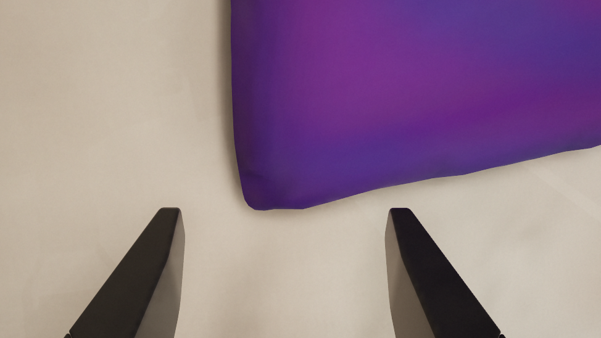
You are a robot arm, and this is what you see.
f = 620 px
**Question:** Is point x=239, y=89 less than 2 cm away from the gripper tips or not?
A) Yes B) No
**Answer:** B) No

